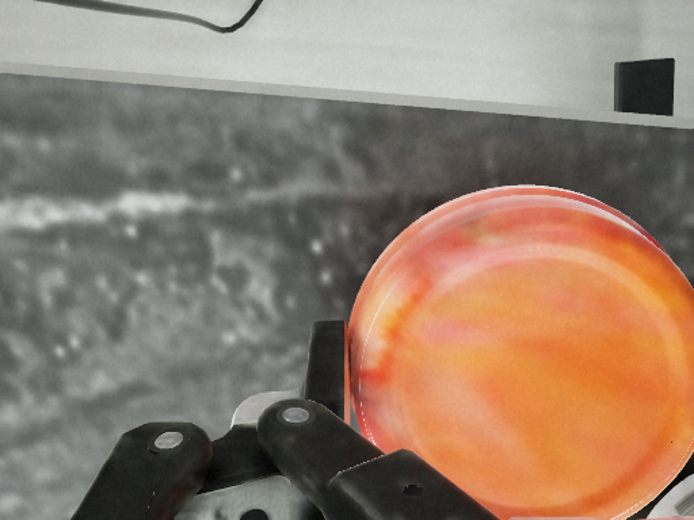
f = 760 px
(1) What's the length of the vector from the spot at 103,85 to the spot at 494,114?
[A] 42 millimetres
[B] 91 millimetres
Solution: B
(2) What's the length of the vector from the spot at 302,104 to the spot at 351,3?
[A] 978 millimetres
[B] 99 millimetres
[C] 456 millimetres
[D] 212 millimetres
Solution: A
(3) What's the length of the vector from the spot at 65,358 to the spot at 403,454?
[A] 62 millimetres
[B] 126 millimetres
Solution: B
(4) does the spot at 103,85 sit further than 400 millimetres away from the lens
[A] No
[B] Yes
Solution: A
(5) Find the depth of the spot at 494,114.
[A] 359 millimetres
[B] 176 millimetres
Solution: B
